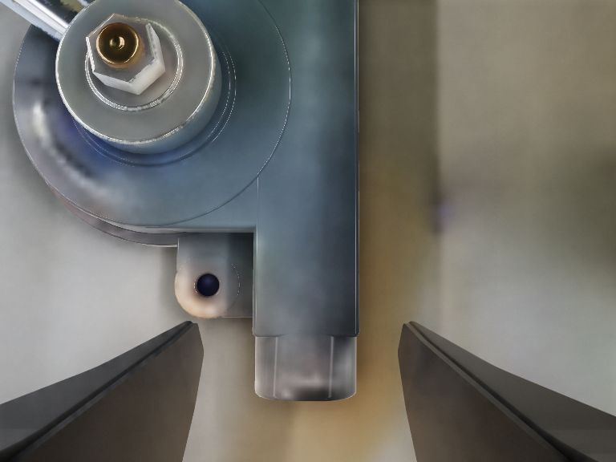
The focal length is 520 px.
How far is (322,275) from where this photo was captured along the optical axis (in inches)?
4.98

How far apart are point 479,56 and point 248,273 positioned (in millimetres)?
93

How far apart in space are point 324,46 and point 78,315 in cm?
10.0

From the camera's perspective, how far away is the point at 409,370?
0.106m

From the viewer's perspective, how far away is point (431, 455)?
0.299 feet

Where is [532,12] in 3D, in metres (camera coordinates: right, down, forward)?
(0.067, -0.065, 0.156)

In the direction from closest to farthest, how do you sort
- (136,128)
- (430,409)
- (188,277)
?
(430,409), (136,128), (188,277)

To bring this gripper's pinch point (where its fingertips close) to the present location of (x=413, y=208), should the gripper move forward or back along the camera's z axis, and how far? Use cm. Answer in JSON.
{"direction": "forward", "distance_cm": 3.4}

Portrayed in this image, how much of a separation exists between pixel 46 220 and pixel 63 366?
41 mm

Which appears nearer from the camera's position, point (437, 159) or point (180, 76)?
point (180, 76)

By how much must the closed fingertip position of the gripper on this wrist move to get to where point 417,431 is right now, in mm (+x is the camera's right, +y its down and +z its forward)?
(23, 15, -16)

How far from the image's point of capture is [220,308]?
13.8cm

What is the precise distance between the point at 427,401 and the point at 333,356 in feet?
0.120

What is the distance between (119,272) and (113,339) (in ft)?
0.062

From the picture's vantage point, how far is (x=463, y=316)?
0.148 metres

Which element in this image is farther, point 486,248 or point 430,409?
point 486,248

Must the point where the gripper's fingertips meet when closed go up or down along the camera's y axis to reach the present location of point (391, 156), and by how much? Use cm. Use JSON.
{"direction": "up", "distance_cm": 4.5}

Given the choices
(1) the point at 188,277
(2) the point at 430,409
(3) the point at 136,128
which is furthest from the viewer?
(1) the point at 188,277

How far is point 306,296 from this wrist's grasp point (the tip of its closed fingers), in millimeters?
12

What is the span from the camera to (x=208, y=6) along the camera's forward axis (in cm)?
13.2

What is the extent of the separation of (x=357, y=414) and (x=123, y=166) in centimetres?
9.1

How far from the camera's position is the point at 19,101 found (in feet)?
0.425

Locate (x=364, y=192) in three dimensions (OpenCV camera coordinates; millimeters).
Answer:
(16, -11, 151)

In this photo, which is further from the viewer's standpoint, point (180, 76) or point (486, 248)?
point (486, 248)

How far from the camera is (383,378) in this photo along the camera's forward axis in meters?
0.146

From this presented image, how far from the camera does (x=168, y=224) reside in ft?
0.419

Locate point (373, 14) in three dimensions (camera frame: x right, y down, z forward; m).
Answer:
(0.019, -0.064, 0.155)
